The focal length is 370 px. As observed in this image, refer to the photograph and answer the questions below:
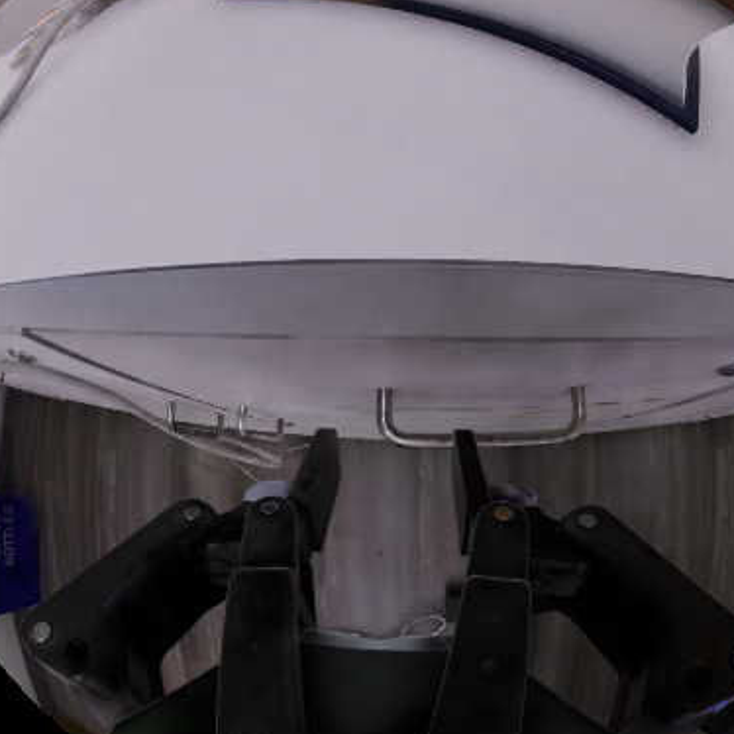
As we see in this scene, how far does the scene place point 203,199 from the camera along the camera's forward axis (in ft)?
0.20

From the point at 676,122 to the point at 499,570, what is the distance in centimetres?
11.3

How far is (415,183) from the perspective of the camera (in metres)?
0.06

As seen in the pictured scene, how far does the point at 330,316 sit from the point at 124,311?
0.189 feet

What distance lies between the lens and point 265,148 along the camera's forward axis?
0.06 metres

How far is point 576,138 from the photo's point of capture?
57mm

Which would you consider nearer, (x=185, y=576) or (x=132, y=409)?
(x=185, y=576)

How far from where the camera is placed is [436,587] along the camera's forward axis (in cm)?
80.0

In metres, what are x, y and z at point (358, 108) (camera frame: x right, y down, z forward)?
(-0.003, -0.053, 0.064)

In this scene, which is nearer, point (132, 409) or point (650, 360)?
point (650, 360)

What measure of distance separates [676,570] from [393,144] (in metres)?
0.10

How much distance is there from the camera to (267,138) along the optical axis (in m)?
0.06

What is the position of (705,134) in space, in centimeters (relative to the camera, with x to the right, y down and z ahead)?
(9.1, -6.1, 5.4)

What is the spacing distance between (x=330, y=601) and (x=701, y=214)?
3.326ft

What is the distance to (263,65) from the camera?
73mm

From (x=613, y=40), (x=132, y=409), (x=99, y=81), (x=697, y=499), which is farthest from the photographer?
(x=697, y=499)

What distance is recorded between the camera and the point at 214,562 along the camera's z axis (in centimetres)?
7.6
